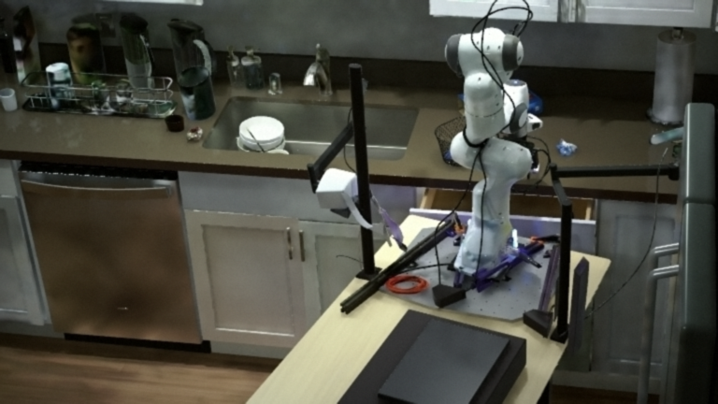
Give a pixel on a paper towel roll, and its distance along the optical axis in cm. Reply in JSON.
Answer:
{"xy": [668, 85], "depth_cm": 461.7}

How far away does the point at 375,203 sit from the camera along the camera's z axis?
4.01 m

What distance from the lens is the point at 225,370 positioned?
517.3 cm

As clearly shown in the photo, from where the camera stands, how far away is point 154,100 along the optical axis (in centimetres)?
489.1

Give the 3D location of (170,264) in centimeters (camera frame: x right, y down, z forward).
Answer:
(-68.8, 22.7, 494.8)

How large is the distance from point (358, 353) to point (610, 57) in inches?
64.48

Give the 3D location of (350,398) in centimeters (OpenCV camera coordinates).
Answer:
(-2.3, 51.2, 352.7)

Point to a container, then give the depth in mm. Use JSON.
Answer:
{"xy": [54, 70], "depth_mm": 4956}

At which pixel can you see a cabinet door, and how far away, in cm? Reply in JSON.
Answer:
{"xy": [231, 246], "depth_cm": 485.2}

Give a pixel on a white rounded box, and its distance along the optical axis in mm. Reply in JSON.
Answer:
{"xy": [338, 190], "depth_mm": 3971}

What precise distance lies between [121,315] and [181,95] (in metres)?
0.89

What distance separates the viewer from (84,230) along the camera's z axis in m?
4.93

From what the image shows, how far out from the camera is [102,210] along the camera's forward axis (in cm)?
486.7

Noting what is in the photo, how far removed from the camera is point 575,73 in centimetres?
486.9

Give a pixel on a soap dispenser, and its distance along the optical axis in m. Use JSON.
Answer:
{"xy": [251, 72], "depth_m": 5.037}

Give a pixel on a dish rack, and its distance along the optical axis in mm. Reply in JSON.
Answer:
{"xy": [154, 109], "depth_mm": 4988}

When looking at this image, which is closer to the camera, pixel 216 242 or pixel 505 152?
pixel 505 152

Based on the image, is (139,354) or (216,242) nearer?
(216,242)

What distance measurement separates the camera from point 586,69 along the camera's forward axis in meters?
4.86

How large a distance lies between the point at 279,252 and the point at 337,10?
35.77 inches

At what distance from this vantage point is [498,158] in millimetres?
3907

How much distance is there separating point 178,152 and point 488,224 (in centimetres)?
124.5

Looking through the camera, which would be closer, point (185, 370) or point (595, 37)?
point (595, 37)
